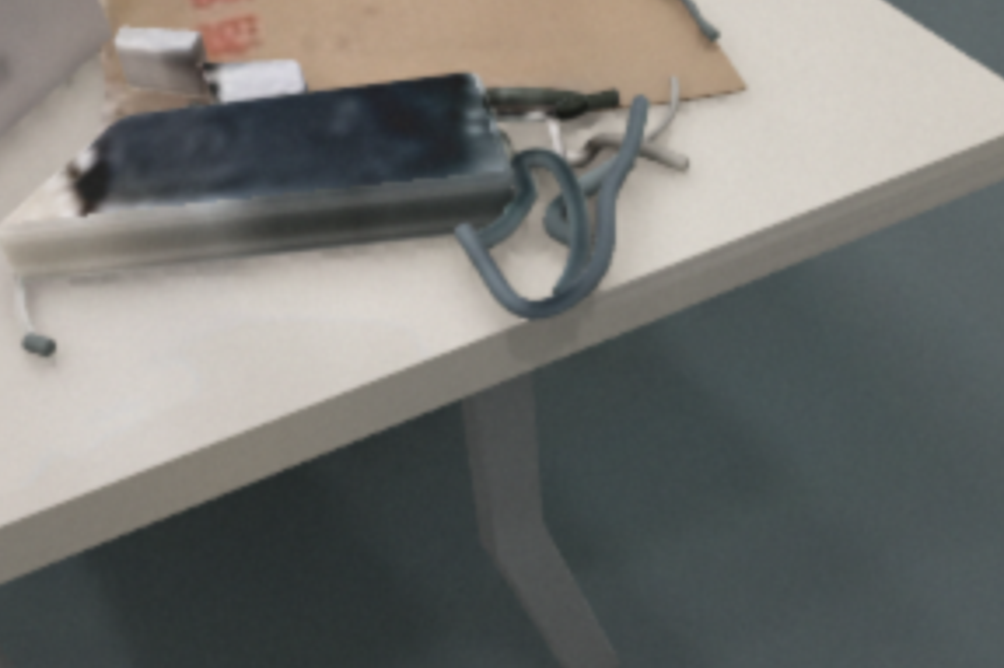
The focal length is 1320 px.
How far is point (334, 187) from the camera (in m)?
0.673
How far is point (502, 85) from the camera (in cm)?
78.3
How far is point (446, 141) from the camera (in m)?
0.695
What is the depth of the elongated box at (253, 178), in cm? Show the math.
Physical size: about 24.8 cm
Edges: (18, 208), (503, 148)
Size in pixels = sqrt((503 - 18)^2 + (208 - 148)^2) = 489 px
Distance = focal length * physical size / size in pixels = 1320 * 24.8 / 489 = 66.9 cm
